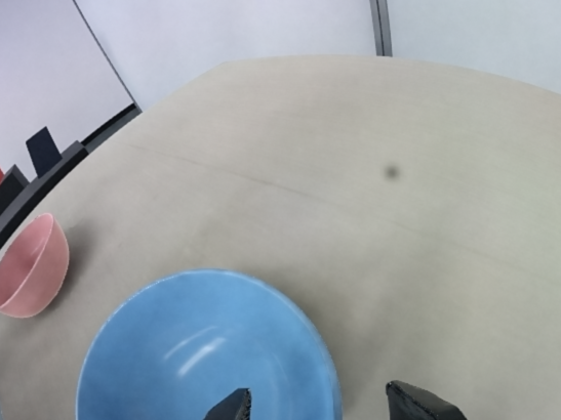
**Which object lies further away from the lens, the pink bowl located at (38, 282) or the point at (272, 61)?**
point at (272, 61)

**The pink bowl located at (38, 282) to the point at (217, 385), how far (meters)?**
0.204

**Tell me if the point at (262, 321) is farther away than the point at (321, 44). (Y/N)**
N.

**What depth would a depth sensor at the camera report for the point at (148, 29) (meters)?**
1.077

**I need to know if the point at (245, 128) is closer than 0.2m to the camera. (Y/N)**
N.

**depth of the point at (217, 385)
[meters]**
0.136

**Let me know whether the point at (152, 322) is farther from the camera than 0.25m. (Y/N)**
N.

